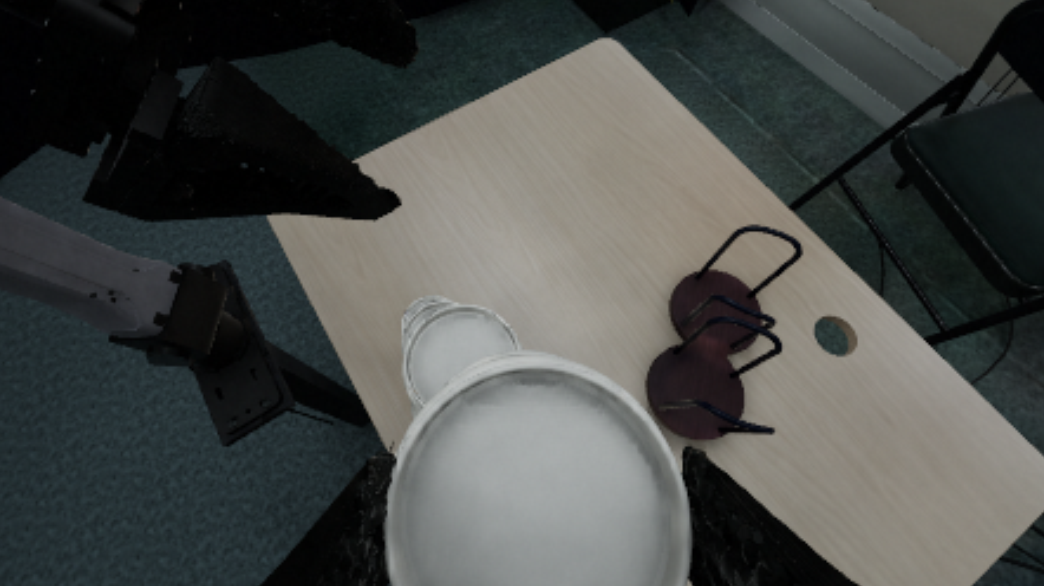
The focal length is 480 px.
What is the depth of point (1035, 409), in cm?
116.9
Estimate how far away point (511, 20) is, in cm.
170.9
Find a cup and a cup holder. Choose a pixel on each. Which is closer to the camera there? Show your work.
Cup: at (494, 480), depth ≈ 10.0 cm
Cup holder: at (716, 331), depth ≈ 57.2 cm
Compare the depths: 10.0 < 57.2
Closer to the camera: cup
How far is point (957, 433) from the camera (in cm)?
54.0
